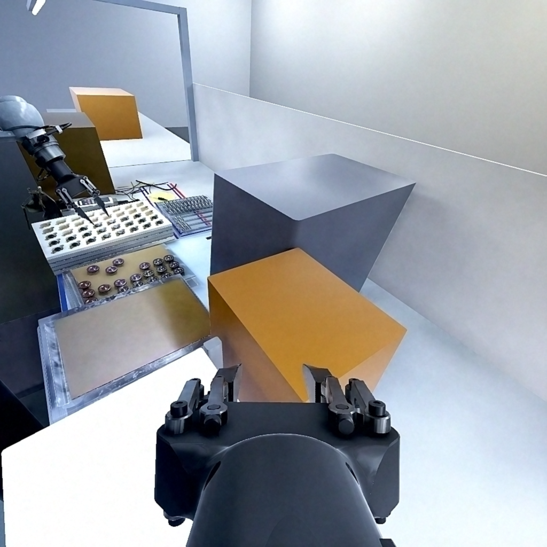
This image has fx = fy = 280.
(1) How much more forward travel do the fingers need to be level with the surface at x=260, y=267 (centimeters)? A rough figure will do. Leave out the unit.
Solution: 20
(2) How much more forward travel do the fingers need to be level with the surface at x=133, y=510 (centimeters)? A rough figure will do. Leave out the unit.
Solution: 2
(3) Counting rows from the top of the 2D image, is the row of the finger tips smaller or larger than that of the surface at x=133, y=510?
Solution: smaller
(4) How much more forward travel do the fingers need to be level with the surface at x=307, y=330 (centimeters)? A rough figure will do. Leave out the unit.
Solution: 11
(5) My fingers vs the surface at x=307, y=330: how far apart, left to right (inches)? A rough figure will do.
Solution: right: 2
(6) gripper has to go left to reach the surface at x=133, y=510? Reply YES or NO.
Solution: YES
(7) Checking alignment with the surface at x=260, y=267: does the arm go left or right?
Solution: left
